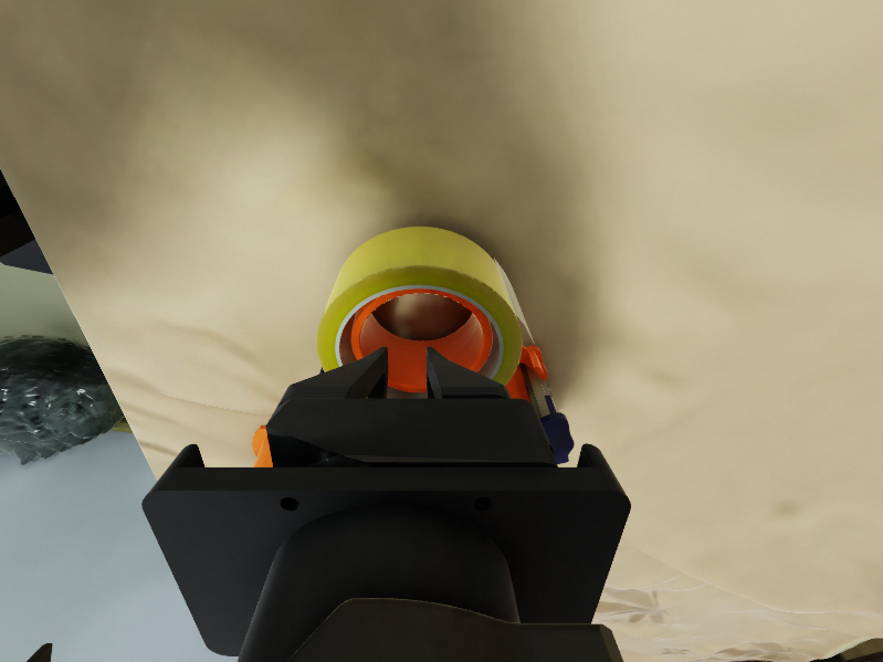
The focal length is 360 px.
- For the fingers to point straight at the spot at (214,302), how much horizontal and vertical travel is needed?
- Correction is 0.115 metres left and 0.012 metres up.
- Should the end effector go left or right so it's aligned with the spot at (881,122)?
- From what I can see, right.
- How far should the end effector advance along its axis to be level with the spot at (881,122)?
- About 0.020 metres, forward only.
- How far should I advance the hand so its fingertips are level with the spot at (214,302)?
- The spot at (214,302) is 0.044 metres ahead.
